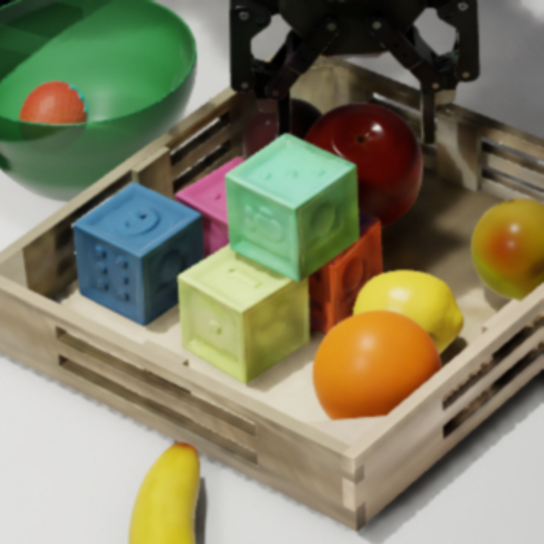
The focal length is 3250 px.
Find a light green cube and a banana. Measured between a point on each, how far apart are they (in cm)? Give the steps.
Light green cube: pixel (217, 293), depth ≈ 184.4 cm
Banana: pixel (157, 529), depth ≈ 172.2 cm
Offset across the image ≈ 13.0 cm
Depth offset = 184.4 − 172.2 = 12.2 cm
Distance = √(offset across the image² + depth offset²) = √(13.0² + 12.2²) = 17.8 cm
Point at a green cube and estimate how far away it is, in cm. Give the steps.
Location: (304, 227)
Opposite edges: (263, 266), (320, 147)
Span in pixels = √((320 − 263)² + (266 − 147)²) = 132 px
True span ≈ 7.5 cm
Distance from the camera = focal length × true span / span in pixels = 3250 × 7.5 / 132 = 184.7 cm
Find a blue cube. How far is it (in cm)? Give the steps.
Location: (137, 233)
Opposite edges: (105, 308), (162, 195)
Span in pixels = √((162 − 105)² + (308 − 195)²) = 127 px
True span ≈ 7.5 cm
Distance from the camera = focal length × true span / span in pixels = 3250 × 7.5 / 127 = 191.9 cm
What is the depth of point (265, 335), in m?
1.855
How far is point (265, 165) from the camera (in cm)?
185.2
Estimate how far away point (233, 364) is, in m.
1.864
